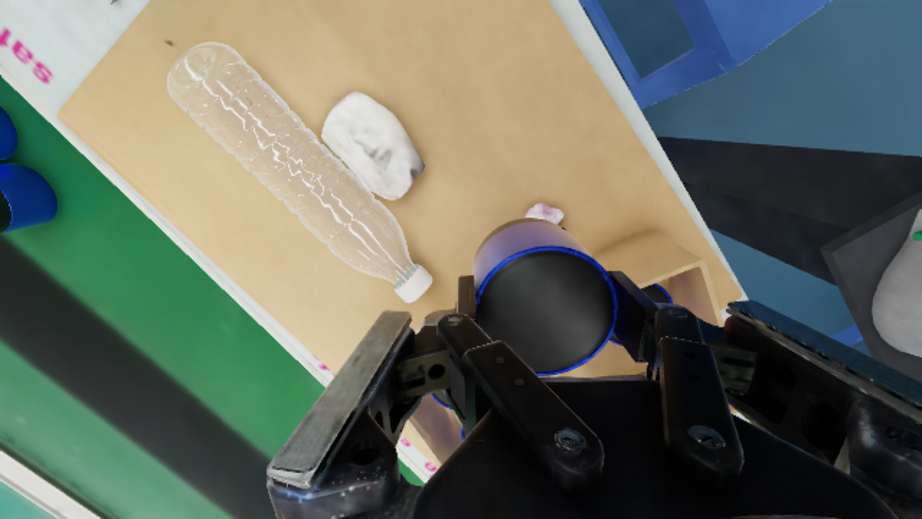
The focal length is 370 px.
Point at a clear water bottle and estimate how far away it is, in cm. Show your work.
Pixel: (352, 224)
Endpoints: (270, 191), (319, 142)
Size in pixels = sqrt((319 - 270)^2 + (191 - 142)^2) = 69 px
Real size ≈ 5.3 cm
Depth = focal length * real size / size in pixels = 370 * 5.3 / 69 = 28.4 cm
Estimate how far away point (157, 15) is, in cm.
28.8
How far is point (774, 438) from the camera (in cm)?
7.6
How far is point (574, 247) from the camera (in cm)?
14.5
